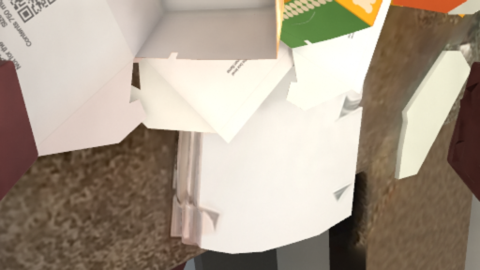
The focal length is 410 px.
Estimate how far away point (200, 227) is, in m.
0.48
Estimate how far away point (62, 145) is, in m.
0.29
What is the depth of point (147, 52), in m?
0.32
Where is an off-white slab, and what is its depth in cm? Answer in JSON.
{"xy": [452, 79], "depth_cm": 82.7}
